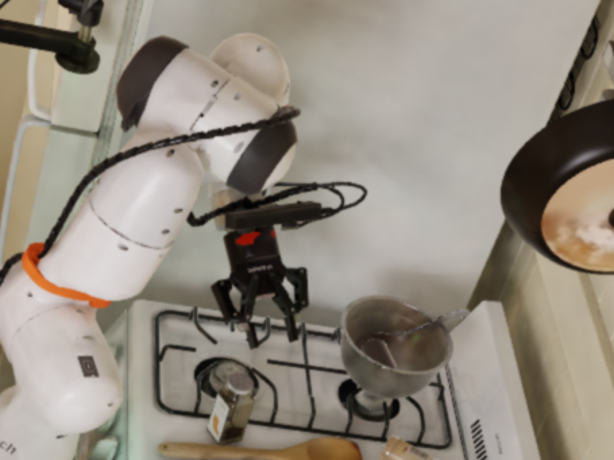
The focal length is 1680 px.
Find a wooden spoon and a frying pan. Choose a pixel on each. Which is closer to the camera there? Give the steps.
Wooden spoon: pixel (307, 456), depth: about 243.5 cm
Frying pan: pixel (584, 194), depth: about 173.5 cm
Compare the depths: 173.5 < 243.5
Closer: frying pan
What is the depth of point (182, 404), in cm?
250.1
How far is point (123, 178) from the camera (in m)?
1.845
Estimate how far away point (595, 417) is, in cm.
236.9
